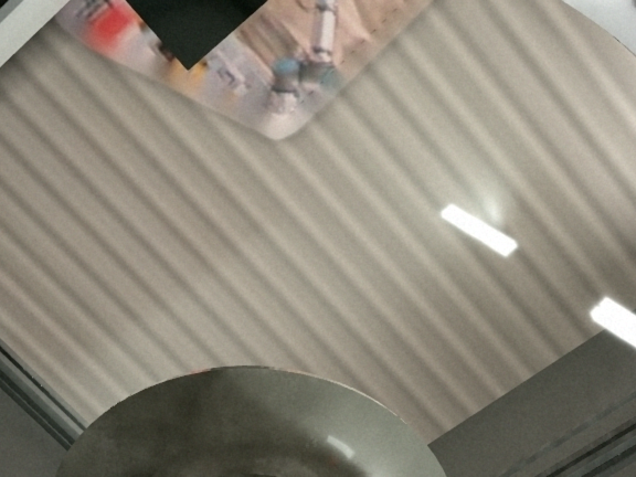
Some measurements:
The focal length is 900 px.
Tell me if point (214, 411) is beyond 30 centimetres from the camera.
=> no
How far away from the viewer does point (374, 458) sit?
=> 15.3 centimetres
In this picture, how far from the camera is point (75, 454)?
=> 15.4 centimetres
